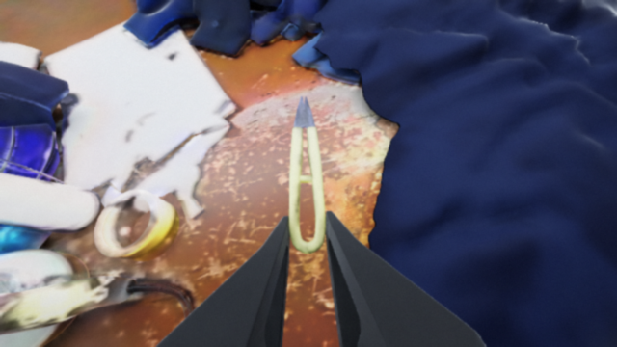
Quick one: depth of the yellow handled thread snips at (304, 247)? No need to be exact. Answer in a sentence.
The depth of the yellow handled thread snips at (304, 247) is 4 in.

please estimate depth for the white sheet at (130, 119)
No need to be exact. Answer in a sentence.
Along the camera's viewing axis, the white sheet at (130, 119) is 13 in out.

Is the separation between the spot at pixel (301, 22) and the camera under 8 in?
No

What's the distance from my viewpoint to the white bottle at (43, 210)? No need to be exact. Answer in a sentence.
Along the camera's viewing axis, the white bottle at (43, 210) is 9 in out.

What's the z-distance of the yellowish tape roll at (117, 222) from the camera? No need to be exact. Answer in a sentence.
The estimated depth of the yellowish tape roll at (117, 222) from the camera is 10 in.

Please compute the straight-line distance between the yellowish tape roll at (117, 222) and the white sheet at (130, 119). No need to be exact. Answer in a sentence.
A string stretched from the yellowish tape roll at (117, 222) to the white sheet at (130, 119) would measure 7 in.

Is the spot at pixel (286, 256) located more distant from the camera compared to the spot at pixel (221, 209)?
No

The spot at pixel (132, 329) is how far from the camera? No need to be exact. Answer in a sentence.
By my estimate, the spot at pixel (132, 329) is 9 in from the camera.

